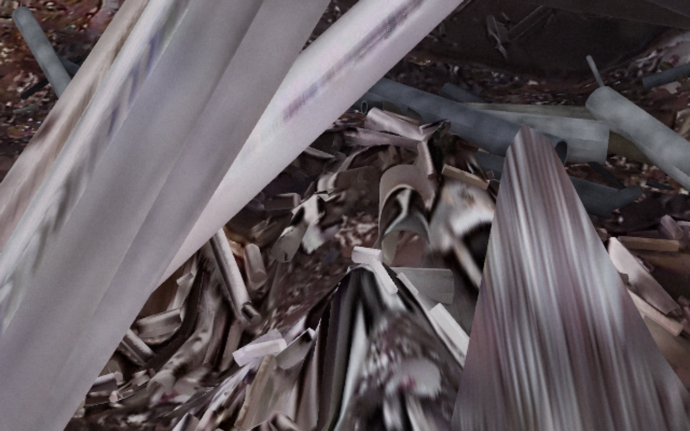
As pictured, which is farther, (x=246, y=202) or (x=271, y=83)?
(x=246, y=202)

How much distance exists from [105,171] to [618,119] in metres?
0.791

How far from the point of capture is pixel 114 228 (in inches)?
39.27

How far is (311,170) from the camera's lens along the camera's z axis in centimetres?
160.4

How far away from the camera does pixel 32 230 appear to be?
3.219 ft

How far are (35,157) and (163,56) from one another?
25.3 cm

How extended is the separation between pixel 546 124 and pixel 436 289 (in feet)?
1.277

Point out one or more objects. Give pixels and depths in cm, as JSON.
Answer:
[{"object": "scrap pipe", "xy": [405, 216], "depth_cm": 134.1}]

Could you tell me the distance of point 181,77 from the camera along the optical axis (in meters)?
1.046

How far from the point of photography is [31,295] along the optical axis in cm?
95.6

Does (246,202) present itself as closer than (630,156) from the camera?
Yes

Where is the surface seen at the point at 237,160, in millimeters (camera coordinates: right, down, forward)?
(-101, -52, 1376)

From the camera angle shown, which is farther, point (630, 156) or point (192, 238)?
point (630, 156)

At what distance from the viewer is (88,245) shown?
0.982m

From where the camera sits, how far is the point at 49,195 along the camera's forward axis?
3.266 ft

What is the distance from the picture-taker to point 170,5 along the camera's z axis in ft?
3.502

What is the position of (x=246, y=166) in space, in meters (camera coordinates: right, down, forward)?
(-0.093, -0.046, 1.379)

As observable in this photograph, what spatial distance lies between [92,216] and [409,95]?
71.7 cm
